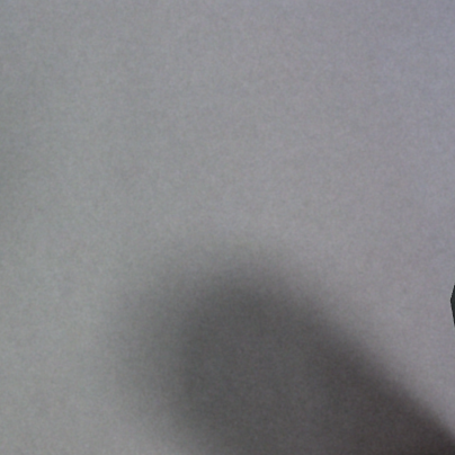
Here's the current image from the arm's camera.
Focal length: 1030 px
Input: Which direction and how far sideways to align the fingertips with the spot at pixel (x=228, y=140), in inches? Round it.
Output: Right 1 in
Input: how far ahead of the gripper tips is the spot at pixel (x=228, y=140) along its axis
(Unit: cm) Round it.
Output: 14 cm
